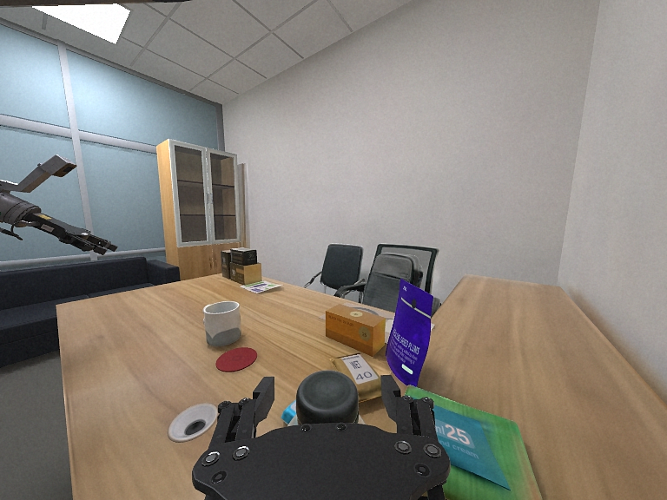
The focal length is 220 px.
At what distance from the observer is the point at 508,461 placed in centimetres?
29.0

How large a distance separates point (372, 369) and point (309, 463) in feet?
1.404

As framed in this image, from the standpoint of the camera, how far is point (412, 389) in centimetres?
41.2

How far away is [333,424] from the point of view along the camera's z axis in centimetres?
9.7

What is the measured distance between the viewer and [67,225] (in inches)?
21.18

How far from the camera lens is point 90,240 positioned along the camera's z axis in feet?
1.898

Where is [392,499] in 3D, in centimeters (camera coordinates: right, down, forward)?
(1.7, 7.2, 6.5)

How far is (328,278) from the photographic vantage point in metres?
2.093

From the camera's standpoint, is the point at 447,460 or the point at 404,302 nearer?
the point at 447,460

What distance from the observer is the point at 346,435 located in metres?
0.090

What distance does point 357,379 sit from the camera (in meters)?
0.430

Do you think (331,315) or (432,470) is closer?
(432,470)

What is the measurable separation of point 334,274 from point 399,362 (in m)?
1.589

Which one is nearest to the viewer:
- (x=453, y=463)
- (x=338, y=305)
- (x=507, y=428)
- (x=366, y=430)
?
(x=366, y=430)

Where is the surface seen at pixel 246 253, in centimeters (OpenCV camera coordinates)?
(-43.4, 1.5, 111.3)

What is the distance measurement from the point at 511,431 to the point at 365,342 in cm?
29.7

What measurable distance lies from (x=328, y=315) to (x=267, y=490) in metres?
0.571
